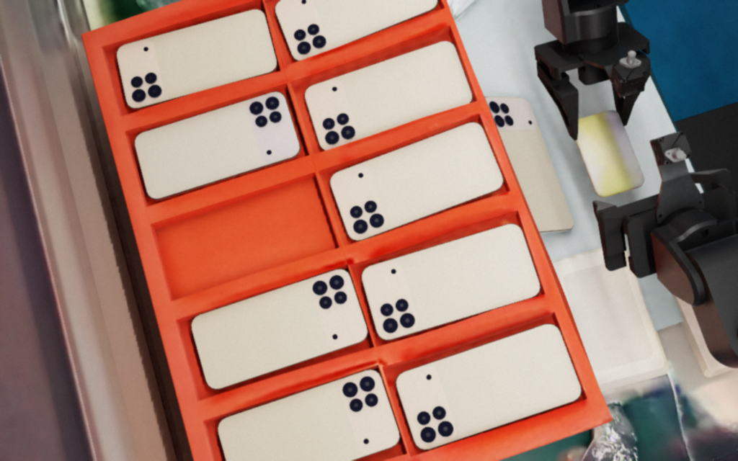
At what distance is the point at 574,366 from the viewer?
956mm

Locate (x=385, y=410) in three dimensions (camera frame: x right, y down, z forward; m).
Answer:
(0.016, 0.173, 0.966)

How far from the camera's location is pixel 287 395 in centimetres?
97.9

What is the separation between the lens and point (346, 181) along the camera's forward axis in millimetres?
1029

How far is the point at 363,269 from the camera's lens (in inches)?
39.90

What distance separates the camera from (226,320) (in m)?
0.999

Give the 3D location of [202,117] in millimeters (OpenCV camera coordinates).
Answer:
(-176, -119, 1060)

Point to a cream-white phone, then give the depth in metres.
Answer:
[359, 199], 1.022 metres

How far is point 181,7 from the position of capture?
108.8cm

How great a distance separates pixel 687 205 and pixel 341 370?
1.188 feet

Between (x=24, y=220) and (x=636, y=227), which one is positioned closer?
(x=24, y=220)

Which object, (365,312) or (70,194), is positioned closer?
(365,312)

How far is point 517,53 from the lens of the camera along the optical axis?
1195 millimetres

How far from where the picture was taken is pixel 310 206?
40.71 inches

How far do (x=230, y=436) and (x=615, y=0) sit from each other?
0.566m

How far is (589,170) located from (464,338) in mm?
238

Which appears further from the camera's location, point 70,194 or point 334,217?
point 70,194

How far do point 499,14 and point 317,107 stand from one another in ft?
0.963
